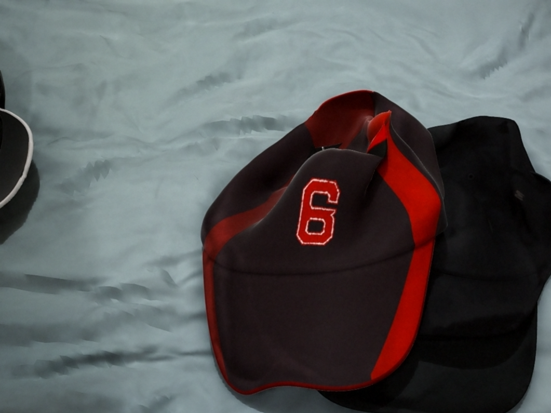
[request] To pick up the dark red-trimmed cap at 313,291, how wide is it across in meters?
[reply] Approx. 0.184 m.
